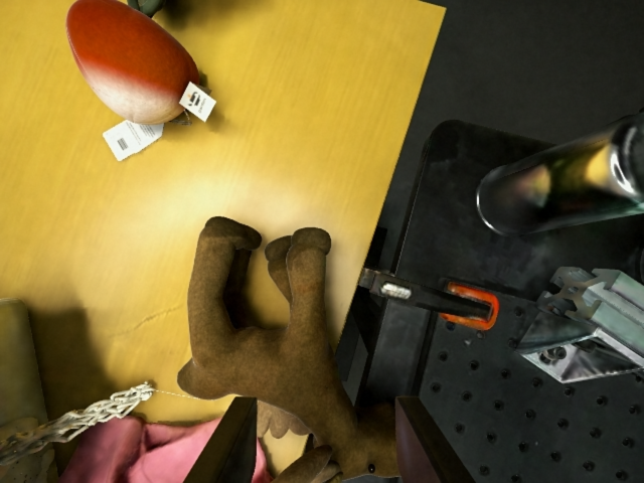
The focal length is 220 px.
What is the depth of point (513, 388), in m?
0.181
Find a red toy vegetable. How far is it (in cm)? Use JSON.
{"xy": [99, 44], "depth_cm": 14.7}
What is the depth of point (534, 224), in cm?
16.4
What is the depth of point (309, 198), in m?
0.208
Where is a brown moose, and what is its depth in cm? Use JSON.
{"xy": [243, 360], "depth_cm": 14.2}
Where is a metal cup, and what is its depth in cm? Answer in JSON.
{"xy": [508, 207], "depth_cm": 17.1}
